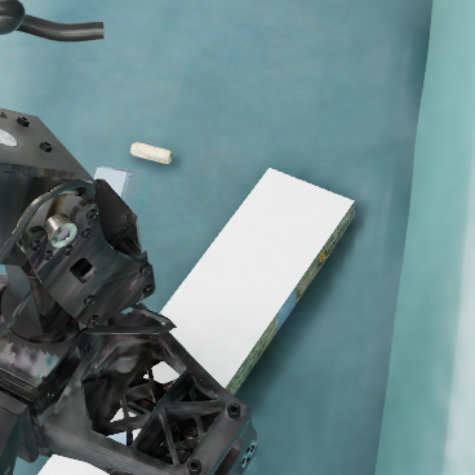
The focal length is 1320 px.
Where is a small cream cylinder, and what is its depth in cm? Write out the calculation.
Pixel: (155, 154)
Endpoints: (131, 148), (171, 158)
Size in pixels = sqrt((171 - 131)^2 + (158 - 148)^2) = 41 px
True size ≈ 2.4 cm
Distance = focal length * true size / size in pixels = 1320 * 2.4 / 41 = 77.3 cm
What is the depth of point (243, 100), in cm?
78.8
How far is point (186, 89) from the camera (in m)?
0.80
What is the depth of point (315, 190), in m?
0.71
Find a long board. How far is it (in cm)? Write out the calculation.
Pixel: (236, 263)
Endpoints: (213, 243), (298, 301)
Size in pixels = sqrt((298 - 213)^2 + (301 - 243)^2) = 103 px
True size ≈ 5.4 cm
Distance = focal length * true size / size in pixels = 1320 * 5.4 / 103 = 69.2 cm
